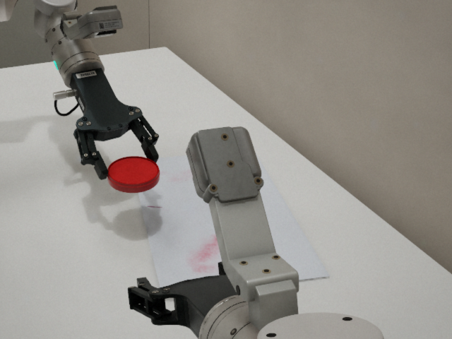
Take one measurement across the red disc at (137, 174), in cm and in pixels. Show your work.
Physical span ≈ 6.3 cm
Edges: (108, 174), (159, 174)
Span in pixels = 159 - 108 = 51 px
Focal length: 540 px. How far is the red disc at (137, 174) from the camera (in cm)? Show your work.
Distance from the camera = focal length * physical span / span in pixels = 540 * 6.3 / 51 = 66.7 cm
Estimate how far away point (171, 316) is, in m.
0.436
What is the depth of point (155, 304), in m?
0.453
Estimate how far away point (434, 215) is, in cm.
67.7
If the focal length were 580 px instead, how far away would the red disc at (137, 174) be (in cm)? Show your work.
Distance from the camera = focal length * physical span / span in pixels = 580 * 6.3 / 51 = 71.6 cm
